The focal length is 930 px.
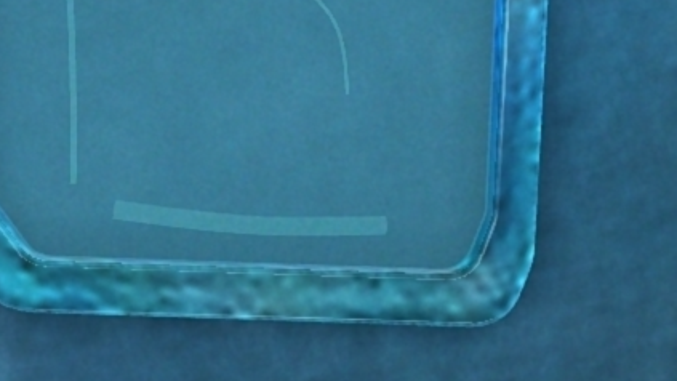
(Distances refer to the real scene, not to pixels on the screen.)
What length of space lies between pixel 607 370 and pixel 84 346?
0.107 metres

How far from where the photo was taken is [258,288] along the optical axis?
179 mm

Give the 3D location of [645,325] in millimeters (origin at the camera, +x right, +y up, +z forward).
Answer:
(62, -28, 197)

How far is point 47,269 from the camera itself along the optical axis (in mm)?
173

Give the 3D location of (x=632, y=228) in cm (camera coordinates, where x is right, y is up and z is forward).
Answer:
(5.8, -0.8, 19.4)

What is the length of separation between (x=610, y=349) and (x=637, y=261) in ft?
0.061

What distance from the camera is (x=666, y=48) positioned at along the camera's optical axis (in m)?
0.191

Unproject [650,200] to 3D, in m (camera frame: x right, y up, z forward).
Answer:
(0.062, -0.002, 0.194)

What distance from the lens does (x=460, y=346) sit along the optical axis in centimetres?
19.3

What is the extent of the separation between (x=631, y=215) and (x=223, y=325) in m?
0.084

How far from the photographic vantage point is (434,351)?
0.630ft

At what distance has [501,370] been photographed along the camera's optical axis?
19.4 centimetres

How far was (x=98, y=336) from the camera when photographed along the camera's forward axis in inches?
7.22

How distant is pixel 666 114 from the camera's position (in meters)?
0.193

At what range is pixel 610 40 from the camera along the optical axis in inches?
7.47
